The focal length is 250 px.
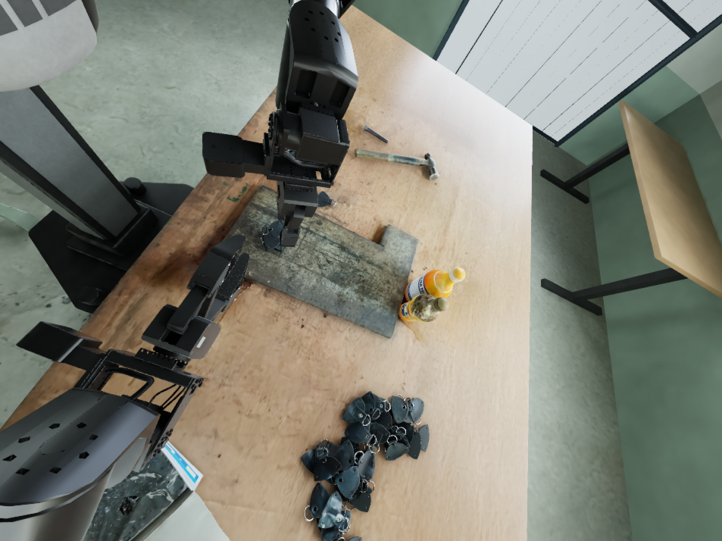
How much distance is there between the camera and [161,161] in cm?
139.1

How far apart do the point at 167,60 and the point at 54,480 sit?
2.262 meters

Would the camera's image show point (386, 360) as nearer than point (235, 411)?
No

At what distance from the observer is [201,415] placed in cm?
45.3

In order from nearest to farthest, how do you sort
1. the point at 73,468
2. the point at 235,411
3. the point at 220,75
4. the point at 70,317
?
the point at 73,468, the point at 235,411, the point at 70,317, the point at 220,75

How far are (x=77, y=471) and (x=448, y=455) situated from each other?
0.621m

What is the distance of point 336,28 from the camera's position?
1.015ft

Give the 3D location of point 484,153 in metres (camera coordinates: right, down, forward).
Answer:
(0.502, -0.467, 1.006)

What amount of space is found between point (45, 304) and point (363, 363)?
4.446ft

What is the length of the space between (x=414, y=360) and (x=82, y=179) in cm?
95.3

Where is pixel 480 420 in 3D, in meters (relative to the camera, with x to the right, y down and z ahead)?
(0.303, 0.377, 0.613)

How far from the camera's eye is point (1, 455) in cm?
17.2

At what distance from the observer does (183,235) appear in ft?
1.799

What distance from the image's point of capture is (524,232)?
3.017 feet

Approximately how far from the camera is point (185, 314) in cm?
29.7

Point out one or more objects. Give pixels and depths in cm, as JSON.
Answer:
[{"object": "riveted fob", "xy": [332, 517], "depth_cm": 44.3}, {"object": "hammer", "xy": [391, 157], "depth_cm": 79.8}]

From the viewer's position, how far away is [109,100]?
55.77 inches

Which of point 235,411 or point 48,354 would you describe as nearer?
point 48,354
